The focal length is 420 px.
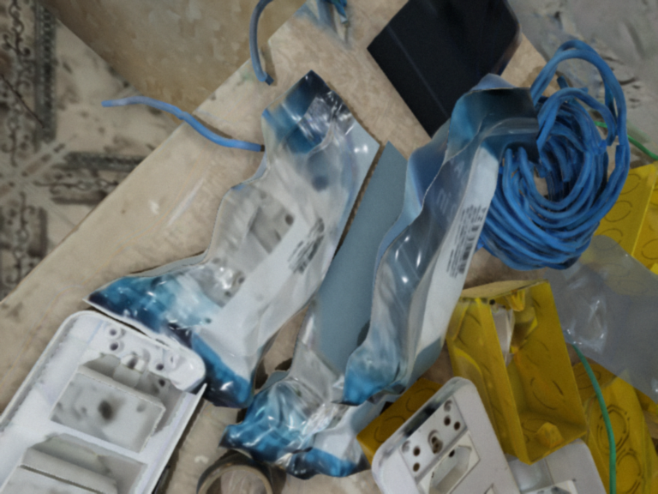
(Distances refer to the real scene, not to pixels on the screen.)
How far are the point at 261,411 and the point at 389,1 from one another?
316 millimetres

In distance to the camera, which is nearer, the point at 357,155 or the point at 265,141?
the point at 265,141

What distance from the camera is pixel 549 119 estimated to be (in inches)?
10.95

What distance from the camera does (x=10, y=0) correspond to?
34.53 inches

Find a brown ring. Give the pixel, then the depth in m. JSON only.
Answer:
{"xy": [227, 464], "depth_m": 0.229}

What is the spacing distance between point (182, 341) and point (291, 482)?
0.371ft

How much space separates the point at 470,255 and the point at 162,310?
0.195 meters

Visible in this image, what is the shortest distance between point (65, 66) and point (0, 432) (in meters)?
0.945

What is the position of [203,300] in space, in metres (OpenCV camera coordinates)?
(-0.068, 0.029, 0.226)

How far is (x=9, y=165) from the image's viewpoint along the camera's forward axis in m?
0.844

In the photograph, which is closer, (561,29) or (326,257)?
(326,257)

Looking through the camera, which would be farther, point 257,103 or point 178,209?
point 257,103

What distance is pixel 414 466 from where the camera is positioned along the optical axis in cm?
23.3

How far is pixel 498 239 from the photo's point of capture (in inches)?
12.12

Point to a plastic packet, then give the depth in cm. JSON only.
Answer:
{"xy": [217, 320], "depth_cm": 22.9}

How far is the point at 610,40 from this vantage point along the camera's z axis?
355mm

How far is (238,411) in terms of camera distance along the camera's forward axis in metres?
0.251

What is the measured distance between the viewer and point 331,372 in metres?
0.240

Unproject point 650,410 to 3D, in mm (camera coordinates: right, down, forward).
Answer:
(255, 129, 332)

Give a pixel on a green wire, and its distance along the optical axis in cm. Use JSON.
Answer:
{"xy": [583, 358], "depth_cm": 33.2}

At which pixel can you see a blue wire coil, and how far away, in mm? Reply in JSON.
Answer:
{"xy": [552, 246], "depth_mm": 302}
